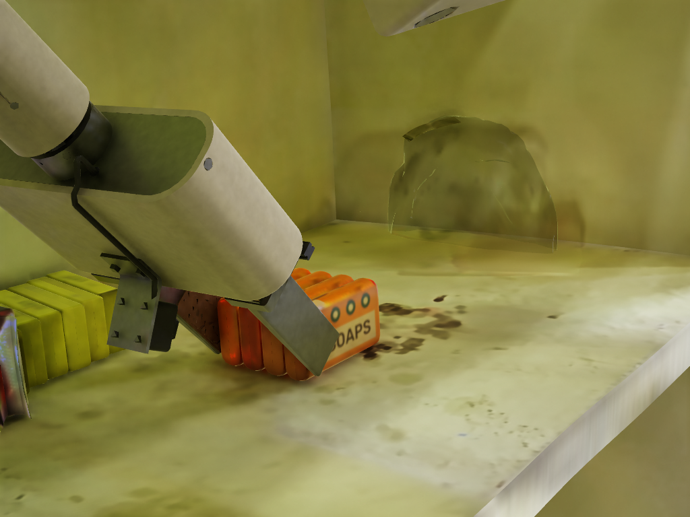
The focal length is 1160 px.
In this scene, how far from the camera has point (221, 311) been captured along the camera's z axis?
2.127 feet

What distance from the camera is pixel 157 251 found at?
0.52 m

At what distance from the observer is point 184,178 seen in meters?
0.47

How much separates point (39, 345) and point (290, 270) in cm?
18.3

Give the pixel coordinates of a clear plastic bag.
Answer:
(441, 202)

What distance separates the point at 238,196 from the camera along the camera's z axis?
495 mm

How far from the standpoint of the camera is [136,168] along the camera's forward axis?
492 millimetres

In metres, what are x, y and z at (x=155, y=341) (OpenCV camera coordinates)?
(-0.090, 0.040, 0.556)

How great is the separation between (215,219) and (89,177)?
6.1 centimetres

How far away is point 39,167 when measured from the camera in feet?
1.73

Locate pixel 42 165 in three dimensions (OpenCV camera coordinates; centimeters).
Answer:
(-13.2, -4.1, 50.6)

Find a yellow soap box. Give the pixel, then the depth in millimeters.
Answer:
[62,303], 660 millimeters

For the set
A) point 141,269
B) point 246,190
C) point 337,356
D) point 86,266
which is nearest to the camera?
point 246,190

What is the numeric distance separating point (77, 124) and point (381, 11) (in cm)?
38.2

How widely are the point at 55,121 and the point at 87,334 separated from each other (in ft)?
0.68

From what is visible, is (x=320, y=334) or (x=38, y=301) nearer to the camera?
(x=320, y=334)

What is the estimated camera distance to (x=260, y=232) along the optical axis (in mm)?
510

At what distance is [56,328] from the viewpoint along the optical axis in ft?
2.12

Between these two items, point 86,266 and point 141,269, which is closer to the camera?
point 141,269
